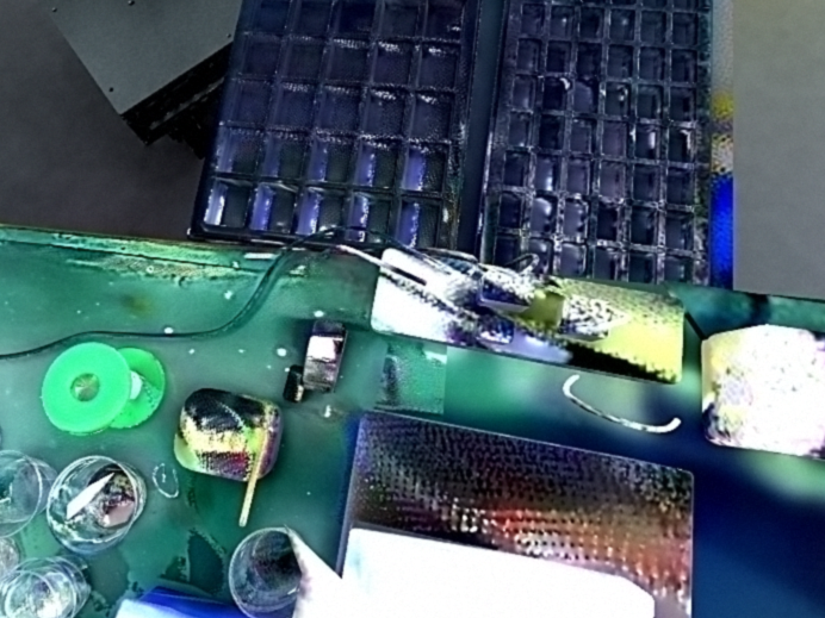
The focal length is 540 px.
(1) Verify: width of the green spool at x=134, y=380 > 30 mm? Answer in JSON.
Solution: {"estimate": true}
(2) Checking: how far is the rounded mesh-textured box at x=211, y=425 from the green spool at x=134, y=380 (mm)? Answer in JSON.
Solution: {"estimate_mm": 91}
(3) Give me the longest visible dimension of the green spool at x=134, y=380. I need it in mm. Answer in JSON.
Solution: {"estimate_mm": 107}
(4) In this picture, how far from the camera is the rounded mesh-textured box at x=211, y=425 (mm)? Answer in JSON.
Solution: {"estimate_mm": 494}
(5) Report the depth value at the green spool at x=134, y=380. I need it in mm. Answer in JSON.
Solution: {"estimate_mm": 519}
